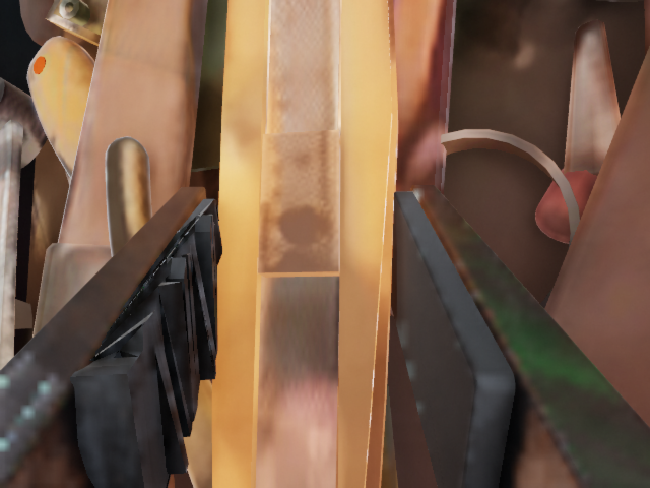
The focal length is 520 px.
### Between the spot at x=646, y=80 and the spot at x=87, y=405, which is at greater depth? Tell me briefly.
Looks like the spot at x=646, y=80.

### Can you tell how far the spot at x=411, y=190 is from the camera in meters? Tell me briefly.
About 0.082 m from the camera.

### How far from the camera would you say the spot at x=307, y=72 is in meters? Tell me briefly.
Somewhere near 0.086 m.

### Give me the range from the camera to the spot at x=615, y=149. In meters, please. Tell me briefly.
Roughly 0.092 m.

